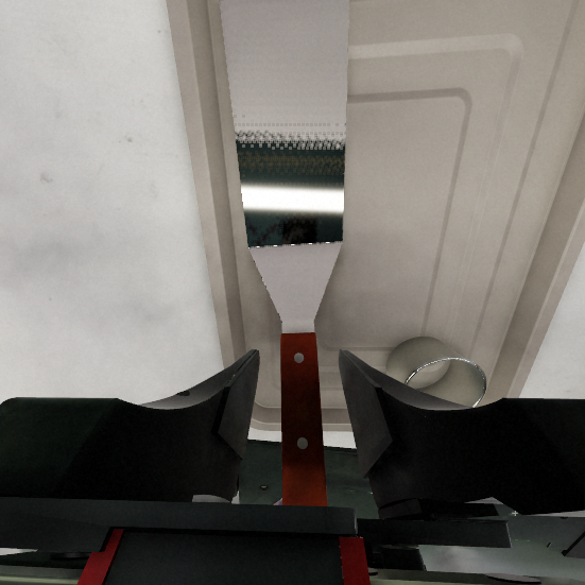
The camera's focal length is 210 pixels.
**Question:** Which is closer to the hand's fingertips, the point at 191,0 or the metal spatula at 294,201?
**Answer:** metal spatula

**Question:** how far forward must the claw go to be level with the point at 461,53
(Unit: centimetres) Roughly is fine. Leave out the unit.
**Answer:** 11

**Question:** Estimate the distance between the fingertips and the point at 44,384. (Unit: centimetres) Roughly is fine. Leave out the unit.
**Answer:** 27

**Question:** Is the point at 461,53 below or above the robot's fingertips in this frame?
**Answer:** above

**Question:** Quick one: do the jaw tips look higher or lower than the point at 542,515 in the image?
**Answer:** higher

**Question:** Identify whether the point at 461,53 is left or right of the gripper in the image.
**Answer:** right

